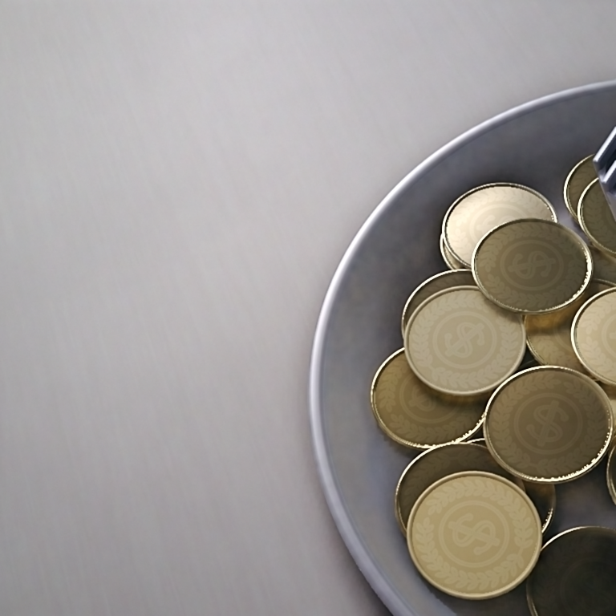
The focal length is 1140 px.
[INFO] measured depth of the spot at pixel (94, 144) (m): 0.39
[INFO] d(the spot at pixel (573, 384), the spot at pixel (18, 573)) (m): 0.16
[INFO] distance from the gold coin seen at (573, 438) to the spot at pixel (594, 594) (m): 0.04
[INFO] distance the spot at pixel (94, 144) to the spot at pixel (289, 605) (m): 0.18
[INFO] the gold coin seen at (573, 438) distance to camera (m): 0.30
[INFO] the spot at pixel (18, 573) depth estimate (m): 0.31
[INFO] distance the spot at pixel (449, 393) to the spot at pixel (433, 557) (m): 0.05
